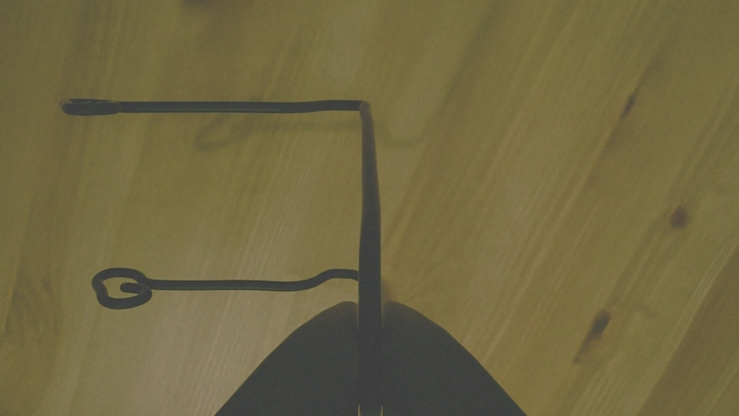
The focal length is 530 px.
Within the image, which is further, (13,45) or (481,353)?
(481,353)

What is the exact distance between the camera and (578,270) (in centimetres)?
31.0

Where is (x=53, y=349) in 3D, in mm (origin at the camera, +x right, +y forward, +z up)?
(-188, 312, -84)

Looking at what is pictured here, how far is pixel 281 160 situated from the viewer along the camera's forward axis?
28.5cm

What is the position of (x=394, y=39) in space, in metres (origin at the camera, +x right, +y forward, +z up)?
(0.013, 0.269, 0.086)

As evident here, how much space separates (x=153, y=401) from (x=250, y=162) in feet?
0.541

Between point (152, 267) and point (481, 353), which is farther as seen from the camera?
point (481, 353)

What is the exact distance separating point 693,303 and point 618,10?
0.593ft

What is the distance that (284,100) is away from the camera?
0.906ft

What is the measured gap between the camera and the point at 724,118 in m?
0.287

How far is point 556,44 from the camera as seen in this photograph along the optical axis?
0.273 metres

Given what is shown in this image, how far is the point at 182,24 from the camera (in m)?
0.264

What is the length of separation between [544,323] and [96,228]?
0.873ft

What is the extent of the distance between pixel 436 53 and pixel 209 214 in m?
0.151

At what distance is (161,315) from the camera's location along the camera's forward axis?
0.309m

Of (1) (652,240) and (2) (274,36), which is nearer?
(2) (274,36)

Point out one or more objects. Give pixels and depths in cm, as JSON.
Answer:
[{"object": "black wire rack", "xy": [372, 273], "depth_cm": 9.7}]

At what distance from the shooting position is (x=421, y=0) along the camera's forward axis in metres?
0.264
